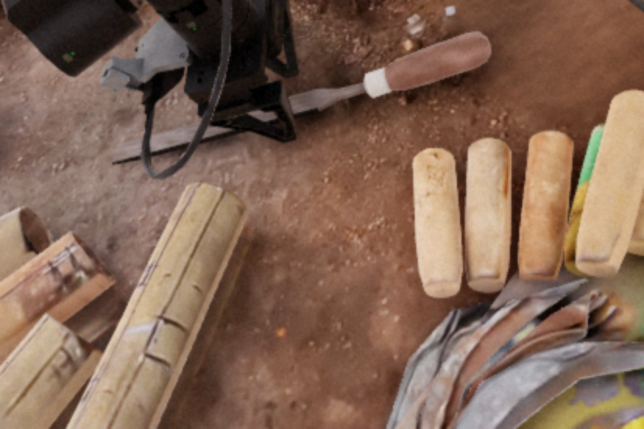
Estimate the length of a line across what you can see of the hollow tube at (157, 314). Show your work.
True span ≈ 5.3 cm
Endpoints: (129, 300), (197, 333)
Apparent span = √((197 - 129)² + (333 - 300)²) = 76 px
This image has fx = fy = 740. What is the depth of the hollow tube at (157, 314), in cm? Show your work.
Distance from the camera = focal length × true span / apparent span = 740 × 5.3 / 76 = 51.6 cm
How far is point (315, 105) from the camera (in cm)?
63.1
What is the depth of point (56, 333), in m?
0.515
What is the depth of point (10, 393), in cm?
49.7
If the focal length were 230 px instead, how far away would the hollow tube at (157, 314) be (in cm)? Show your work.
Distance from the camera = focal length × true span / apparent span = 230 × 5.3 / 76 = 16.0 cm
